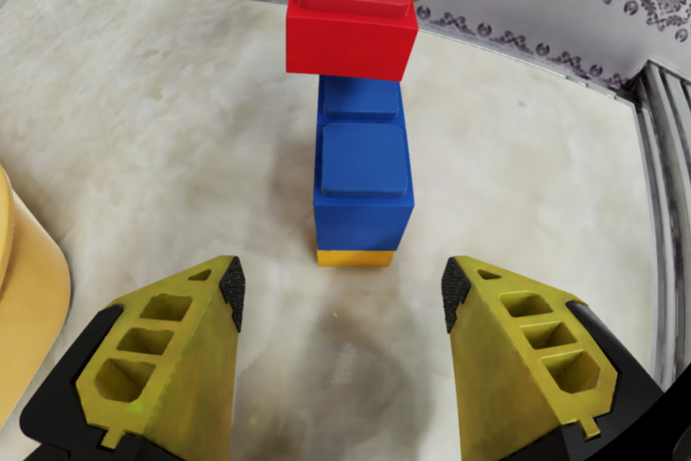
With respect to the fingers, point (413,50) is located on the right.
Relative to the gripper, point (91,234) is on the left.
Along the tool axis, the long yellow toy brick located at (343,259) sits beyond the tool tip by 4 centimeters.
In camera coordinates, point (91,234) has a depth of 17 centimeters.
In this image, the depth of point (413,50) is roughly 24 centimeters.
